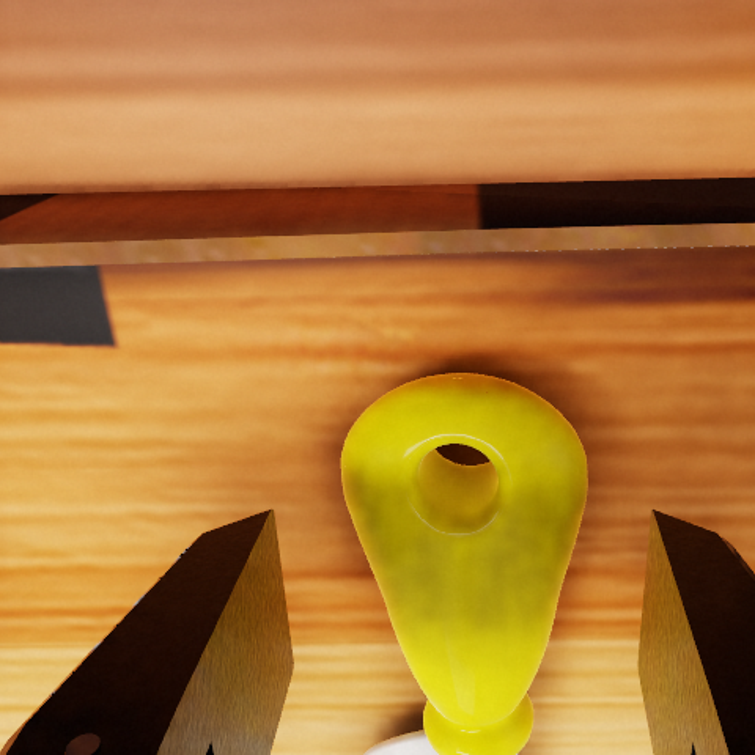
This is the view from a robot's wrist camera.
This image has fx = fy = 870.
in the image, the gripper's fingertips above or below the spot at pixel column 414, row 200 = below
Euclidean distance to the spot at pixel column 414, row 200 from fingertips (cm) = 4.9
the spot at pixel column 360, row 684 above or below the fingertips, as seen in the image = below
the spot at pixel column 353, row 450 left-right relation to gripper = left
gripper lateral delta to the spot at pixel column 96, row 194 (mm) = 45 left
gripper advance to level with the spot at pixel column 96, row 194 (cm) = 1.6
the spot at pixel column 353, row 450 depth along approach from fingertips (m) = 0.007
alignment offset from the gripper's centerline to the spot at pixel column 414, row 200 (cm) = 0.5 left, 4.8 up
